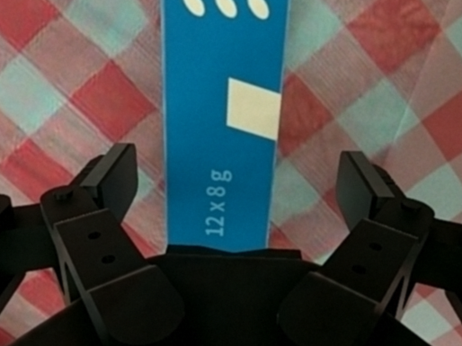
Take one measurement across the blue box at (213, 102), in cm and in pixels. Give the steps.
Actual size ≈ 4.0 cm
Edge pixels: (162, 100), (281, 105)
Size in the image = √((281 - 162)² + (105 - 100)²) = 119 px
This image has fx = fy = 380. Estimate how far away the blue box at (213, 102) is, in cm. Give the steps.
Depth = focal length × actual size / size in the image = 380 × 4.0 / 119 = 12.8 cm
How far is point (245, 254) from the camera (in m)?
0.087
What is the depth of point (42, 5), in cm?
17.8
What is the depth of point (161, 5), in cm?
11.9
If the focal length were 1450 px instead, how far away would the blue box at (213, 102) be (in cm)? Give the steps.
Depth = focal length × actual size / size in the image = 1450 × 4.0 / 119 = 48.7 cm
